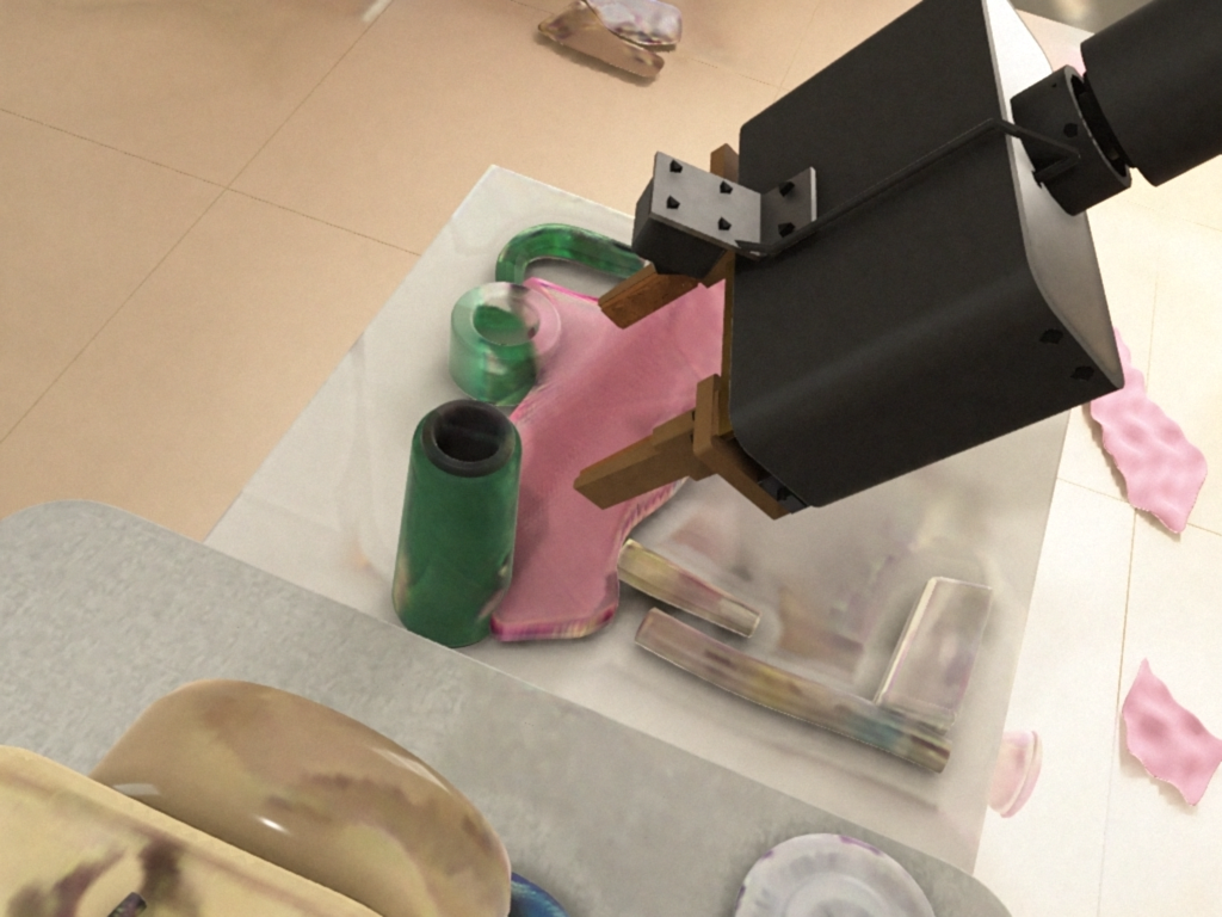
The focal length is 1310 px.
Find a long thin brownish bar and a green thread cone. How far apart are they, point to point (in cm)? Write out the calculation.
Long thin brownish bar: pixel (715, 669), depth ≈ 51.7 cm
Green thread cone: pixel (437, 542), depth ≈ 46.4 cm
Gap across the image ≈ 11.6 cm
Depth gap = 51.7 − 46.4 = 5.3 cm
Distance = √(gap across the image² + depth gap²) = √(11.6² + 5.3²) = 12.8 cm
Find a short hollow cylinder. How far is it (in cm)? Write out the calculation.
Location: (476, 375)
Opposite edges: (450, 330), (551, 355)
Size in pixels = √((551 − 450)² + (355 − 330)²) = 104 px
Actual size ≈ 4.7 cm
Distance from the camera = focal length × actual size / size in pixels = 1310 × 4.7 / 104 = 59.2 cm
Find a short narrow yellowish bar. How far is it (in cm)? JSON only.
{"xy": [642, 577], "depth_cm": 53.8}
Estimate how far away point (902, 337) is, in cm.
31.2
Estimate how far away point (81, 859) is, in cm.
19.4
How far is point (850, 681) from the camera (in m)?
0.536
